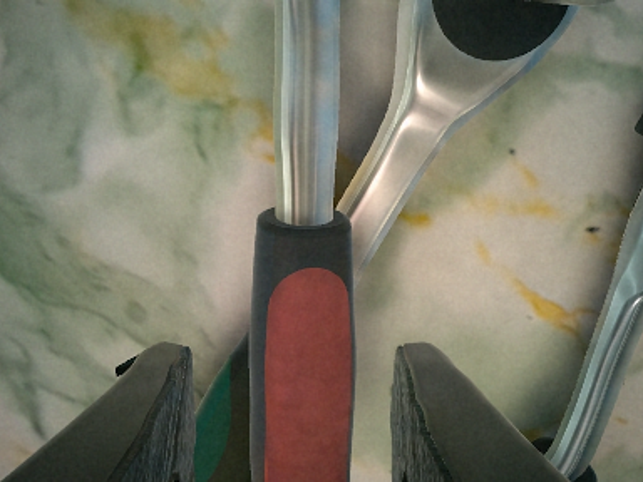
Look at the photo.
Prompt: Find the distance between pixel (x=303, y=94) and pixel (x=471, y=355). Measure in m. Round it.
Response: 0.08

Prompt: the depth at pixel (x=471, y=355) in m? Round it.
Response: 0.17

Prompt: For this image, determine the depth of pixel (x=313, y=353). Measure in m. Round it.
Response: 0.13

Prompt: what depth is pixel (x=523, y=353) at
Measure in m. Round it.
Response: 0.17

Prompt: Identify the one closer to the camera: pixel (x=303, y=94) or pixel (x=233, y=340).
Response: pixel (x=303, y=94)

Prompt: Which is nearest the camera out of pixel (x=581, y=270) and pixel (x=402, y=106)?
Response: pixel (x=402, y=106)

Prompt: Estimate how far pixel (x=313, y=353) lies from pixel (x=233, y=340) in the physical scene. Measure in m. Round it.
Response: 0.04

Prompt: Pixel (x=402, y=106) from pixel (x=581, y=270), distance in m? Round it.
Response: 0.06

